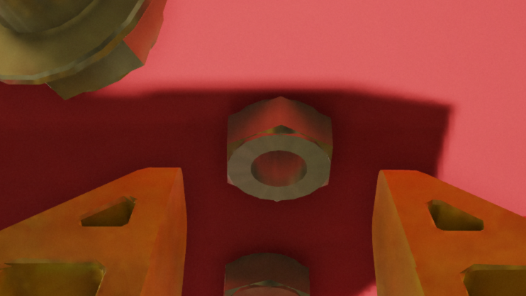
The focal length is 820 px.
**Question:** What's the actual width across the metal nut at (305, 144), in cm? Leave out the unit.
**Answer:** 1.3

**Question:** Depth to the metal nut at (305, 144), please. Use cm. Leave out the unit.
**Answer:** 10.2

